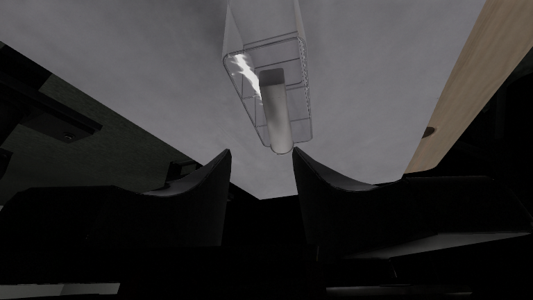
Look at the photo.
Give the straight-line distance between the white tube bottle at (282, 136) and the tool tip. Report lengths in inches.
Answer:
1.5 in
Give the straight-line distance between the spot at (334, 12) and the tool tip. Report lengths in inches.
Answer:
6.6 in
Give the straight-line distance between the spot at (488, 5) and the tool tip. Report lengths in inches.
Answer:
11.9 in
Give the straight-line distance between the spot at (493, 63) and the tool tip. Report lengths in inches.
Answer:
14.7 in
